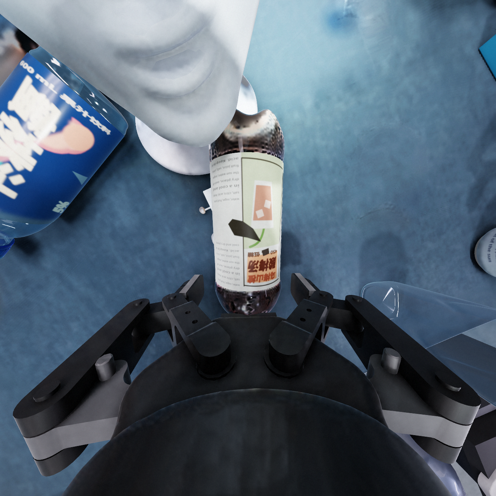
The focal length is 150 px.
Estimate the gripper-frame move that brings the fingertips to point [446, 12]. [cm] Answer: 24cm right, 30cm up and 9cm forward to get there.
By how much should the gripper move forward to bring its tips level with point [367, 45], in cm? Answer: Something like 9cm.
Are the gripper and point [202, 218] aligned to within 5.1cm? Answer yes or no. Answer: no
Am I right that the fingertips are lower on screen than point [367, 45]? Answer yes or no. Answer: Yes.
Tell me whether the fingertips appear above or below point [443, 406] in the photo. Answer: The fingertips appear above point [443, 406] in the photo.
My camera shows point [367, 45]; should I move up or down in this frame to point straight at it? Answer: Camera frame says up.
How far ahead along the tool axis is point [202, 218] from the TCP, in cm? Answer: 5cm or so.
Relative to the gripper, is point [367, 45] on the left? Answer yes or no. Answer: no
